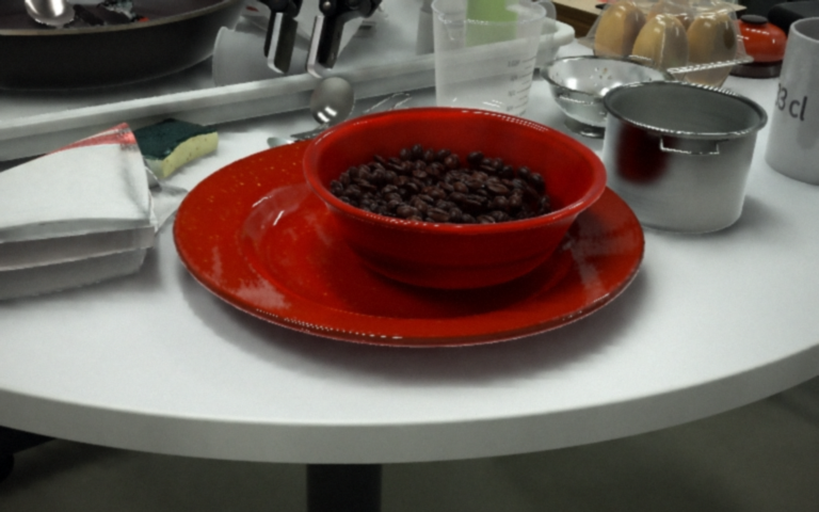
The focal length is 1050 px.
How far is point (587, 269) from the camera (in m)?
0.55
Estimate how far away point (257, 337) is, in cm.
50.9
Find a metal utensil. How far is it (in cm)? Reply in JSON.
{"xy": [337, 105], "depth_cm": 77.2}
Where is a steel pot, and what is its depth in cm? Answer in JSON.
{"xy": [697, 163], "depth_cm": 60.4}
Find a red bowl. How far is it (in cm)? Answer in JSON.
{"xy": [380, 133], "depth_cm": 62.1}
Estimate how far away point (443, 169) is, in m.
0.63
